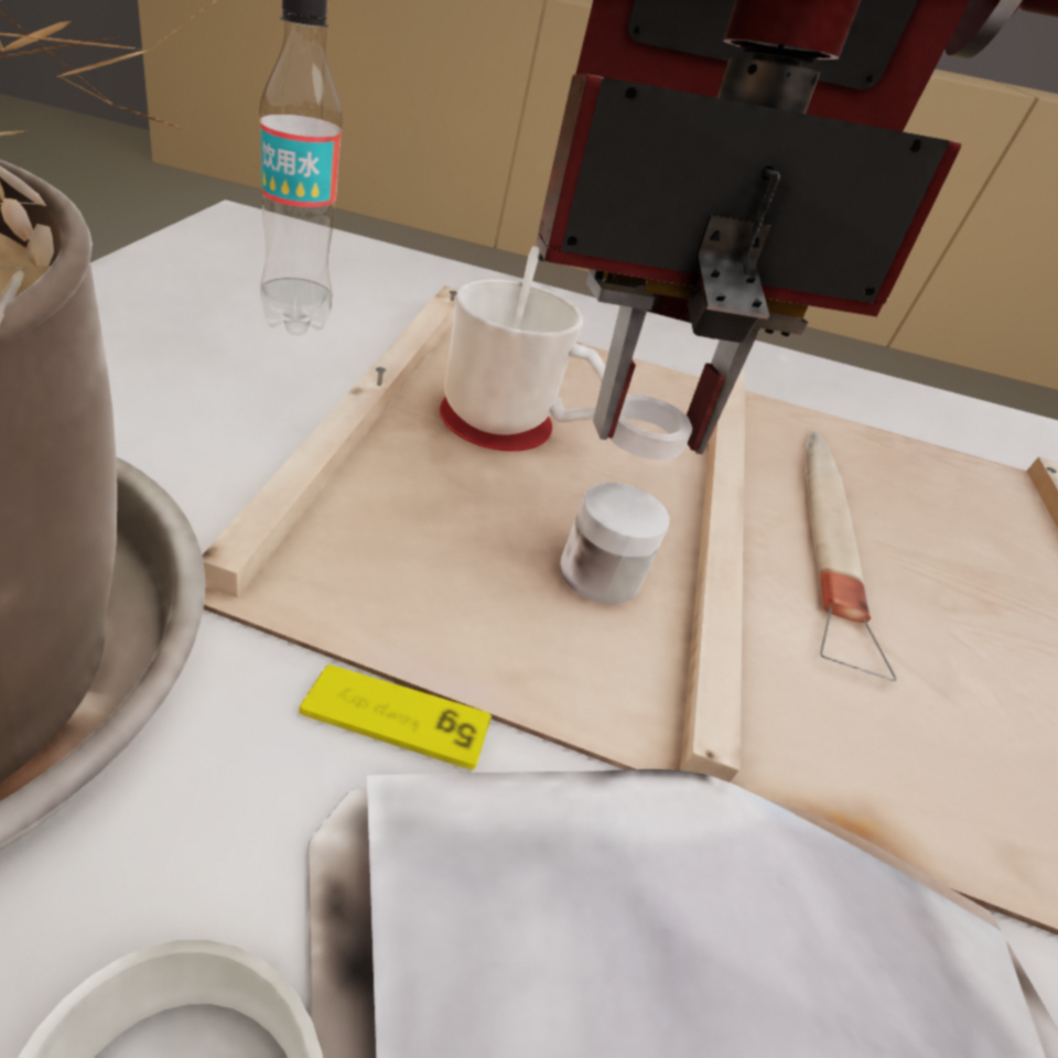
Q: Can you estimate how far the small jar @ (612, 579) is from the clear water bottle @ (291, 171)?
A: 37.9 cm
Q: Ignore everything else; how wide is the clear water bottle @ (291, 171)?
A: 5.8 cm
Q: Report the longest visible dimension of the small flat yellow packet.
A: 8.5 cm
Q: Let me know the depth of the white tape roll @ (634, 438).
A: 38.1 cm
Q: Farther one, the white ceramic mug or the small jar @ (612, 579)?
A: the white ceramic mug
